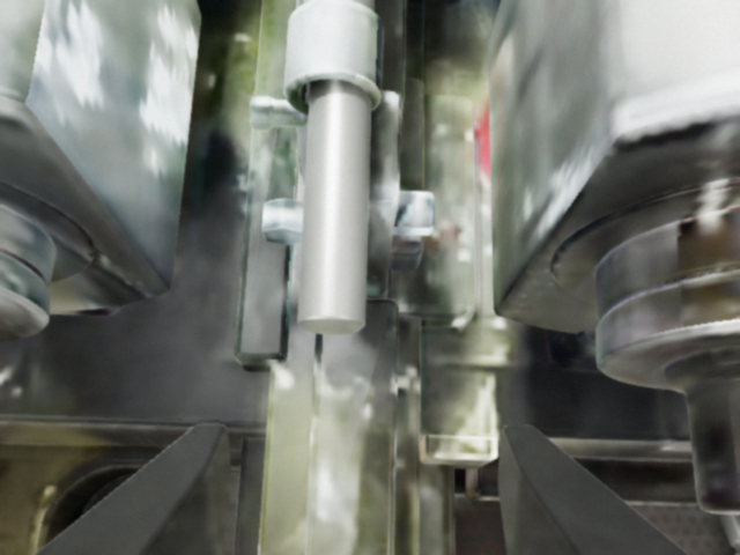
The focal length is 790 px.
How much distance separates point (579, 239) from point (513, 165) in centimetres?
4.1

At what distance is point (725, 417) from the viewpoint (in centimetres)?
13.6

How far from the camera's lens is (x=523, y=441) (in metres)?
0.101

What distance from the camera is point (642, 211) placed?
12.9 centimetres

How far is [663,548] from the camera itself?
0.077m

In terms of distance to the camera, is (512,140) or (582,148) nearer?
(582,148)

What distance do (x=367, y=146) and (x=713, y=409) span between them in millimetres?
81

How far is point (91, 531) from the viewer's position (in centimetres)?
8.0

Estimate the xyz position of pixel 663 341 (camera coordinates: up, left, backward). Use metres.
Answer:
(-0.011, -0.049, -0.132)

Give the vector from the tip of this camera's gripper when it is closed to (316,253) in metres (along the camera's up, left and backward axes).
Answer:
(0.030, 0.009, -0.038)

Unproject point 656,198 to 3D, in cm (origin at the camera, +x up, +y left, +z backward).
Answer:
(1.3, -4.6, -12.6)

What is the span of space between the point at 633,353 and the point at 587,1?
0.061m

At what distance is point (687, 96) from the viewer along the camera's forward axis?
0.335ft

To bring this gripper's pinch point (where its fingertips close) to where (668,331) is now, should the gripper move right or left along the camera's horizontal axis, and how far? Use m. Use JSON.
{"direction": "right", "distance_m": 0.049}

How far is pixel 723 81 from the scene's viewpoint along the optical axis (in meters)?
0.100

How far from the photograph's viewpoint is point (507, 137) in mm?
188

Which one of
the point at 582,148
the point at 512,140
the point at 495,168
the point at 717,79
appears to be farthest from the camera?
the point at 495,168

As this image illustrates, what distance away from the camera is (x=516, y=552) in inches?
3.83

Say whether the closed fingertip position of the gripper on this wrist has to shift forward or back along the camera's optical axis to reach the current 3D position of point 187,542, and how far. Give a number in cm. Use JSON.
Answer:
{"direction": "back", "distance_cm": 2.2}

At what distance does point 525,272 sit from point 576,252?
19mm

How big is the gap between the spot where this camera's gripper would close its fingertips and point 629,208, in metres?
0.060

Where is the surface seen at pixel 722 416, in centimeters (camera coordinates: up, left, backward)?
(-2.4, -6.1, -13.7)

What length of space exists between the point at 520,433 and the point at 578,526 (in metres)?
0.023

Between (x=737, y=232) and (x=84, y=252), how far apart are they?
122 millimetres

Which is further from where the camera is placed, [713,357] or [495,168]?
[495,168]

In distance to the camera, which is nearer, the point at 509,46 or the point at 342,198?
the point at 342,198

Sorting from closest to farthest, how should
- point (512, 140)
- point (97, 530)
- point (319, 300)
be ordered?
point (97, 530)
point (319, 300)
point (512, 140)
